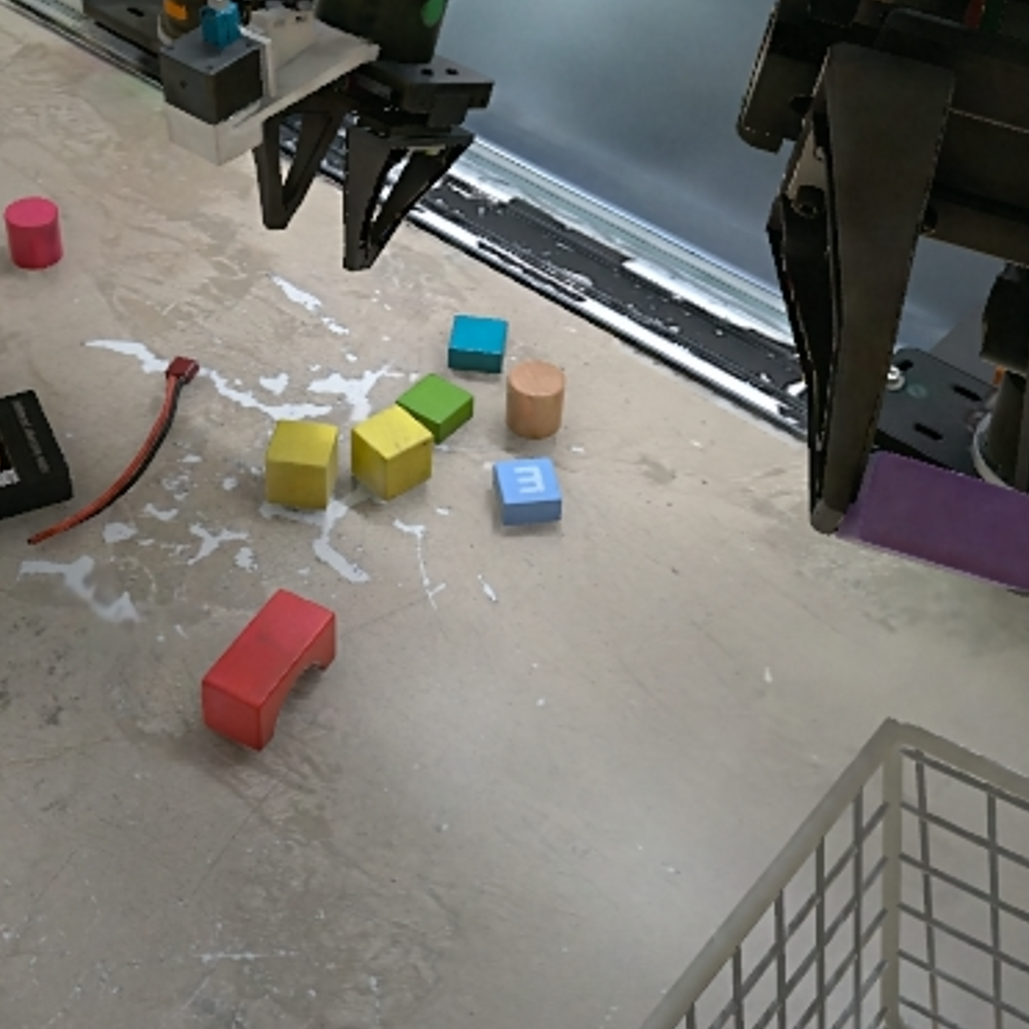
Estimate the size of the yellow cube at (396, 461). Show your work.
True size ≈ 4.0 cm
Edges: (372, 418), (411, 489)
Apparent size = √((411 − 372)² + (489 − 418)²) = 81 px
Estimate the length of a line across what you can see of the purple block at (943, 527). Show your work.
True size ≈ 1.6 cm
Edges: (932, 567), (960, 473)
Apparent size = √((960 − 932)² + (567 − 473)²) = 98 px
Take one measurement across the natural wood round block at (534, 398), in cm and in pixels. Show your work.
True size ≈ 4.0 cm
Edges: (532, 439), (537, 360)
Apparent size = √((537 − 532)² + (439 − 360)²) = 79 px
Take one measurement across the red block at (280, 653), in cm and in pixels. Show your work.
True size ≈ 6.7 cm
Edges: (217, 732), (318, 606)
Apparent size = √((318 − 217)² + (732 − 606)²) = 161 px
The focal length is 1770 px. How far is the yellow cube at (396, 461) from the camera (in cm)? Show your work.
Distance = focal length × true size / apparent size = 1770 × 4.0 / 81 = 87.4 cm
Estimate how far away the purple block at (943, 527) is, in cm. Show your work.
Distance = focal length × true size / apparent size = 1770 × 1.6 / 98 = 28.9 cm
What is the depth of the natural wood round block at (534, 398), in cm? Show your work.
Distance = focal length × true size / apparent size = 1770 × 4.0 / 79 = 89.6 cm
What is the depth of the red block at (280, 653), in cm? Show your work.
Distance = focal length × true size / apparent size = 1770 × 6.7 / 161 = 73.7 cm
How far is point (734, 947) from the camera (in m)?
0.26
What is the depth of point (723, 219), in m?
1.06
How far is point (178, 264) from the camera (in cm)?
100.4
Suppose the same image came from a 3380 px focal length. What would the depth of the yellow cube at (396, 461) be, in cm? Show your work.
Distance = focal length × true size / apparent size = 3380 × 4.0 / 81 = 166.9 cm
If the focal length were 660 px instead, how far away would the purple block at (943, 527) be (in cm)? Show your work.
Distance = focal length × true size / apparent size = 660 × 1.6 / 98 = 10.8 cm
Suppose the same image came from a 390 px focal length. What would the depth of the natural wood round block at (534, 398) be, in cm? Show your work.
Distance = focal length × true size / apparent size = 390 × 4.0 / 79 = 19.7 cm
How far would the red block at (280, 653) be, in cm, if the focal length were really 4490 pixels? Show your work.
Distance = focal length × true size / apparent size = 4490 × 6.7 / 161 = 186.9 cm
